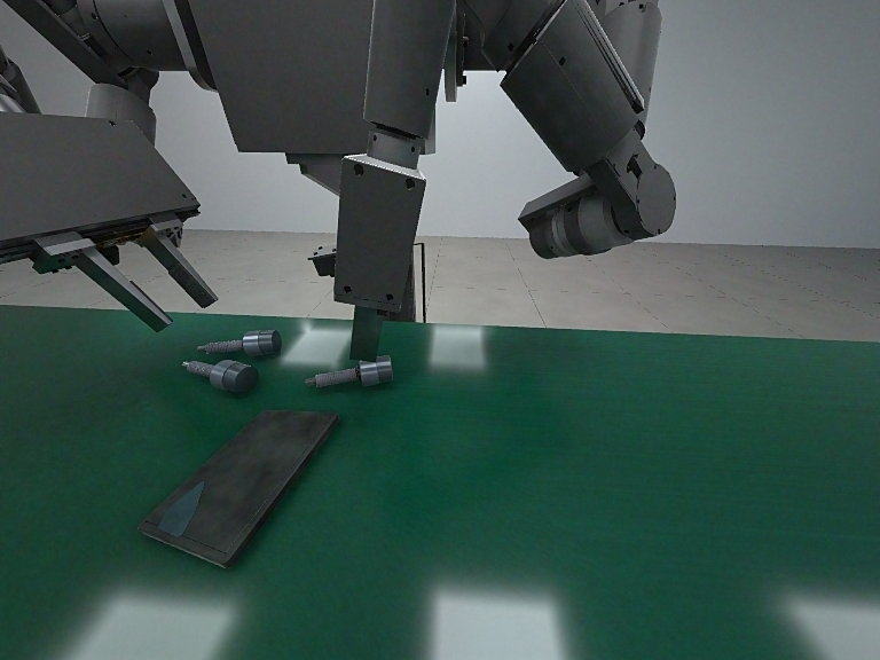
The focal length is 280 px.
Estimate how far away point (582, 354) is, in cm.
37.7
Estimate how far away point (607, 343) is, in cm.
40.0
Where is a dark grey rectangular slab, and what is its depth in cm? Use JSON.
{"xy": [242, 496], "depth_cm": 21.0}
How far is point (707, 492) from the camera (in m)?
0.23
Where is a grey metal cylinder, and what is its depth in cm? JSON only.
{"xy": [375, 377], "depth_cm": 30.7}
